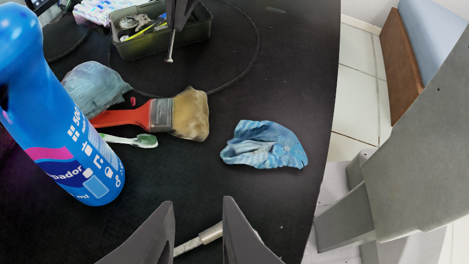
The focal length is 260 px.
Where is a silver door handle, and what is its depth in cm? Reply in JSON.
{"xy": [215, 228], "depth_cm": 22.1}
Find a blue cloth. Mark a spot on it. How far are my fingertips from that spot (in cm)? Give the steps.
Where the fingertips would meet: at (198, 210), depth ≈ 9.3 cm
Blue cloth: at (259, 152), depth ≈ 27.2 cm
Forward = object depth − fingertip depth = 27.2 − 9.3 = 17.9 cm
Right of the fingertips ≈ 5.5 cm
Down from the fingertips ≈ 0.4 cm
Distance = √(forward² + right² + down²) = √(17.9² + 5.5² + 0.4²) = 18.7 cm
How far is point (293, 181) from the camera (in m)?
0.264
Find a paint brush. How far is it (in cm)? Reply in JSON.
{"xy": [181, 110], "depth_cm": 30.3}
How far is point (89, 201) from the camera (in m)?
0.226
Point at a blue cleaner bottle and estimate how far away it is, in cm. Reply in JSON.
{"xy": [76, 156], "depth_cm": 17.9}
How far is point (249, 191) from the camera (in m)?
0.259
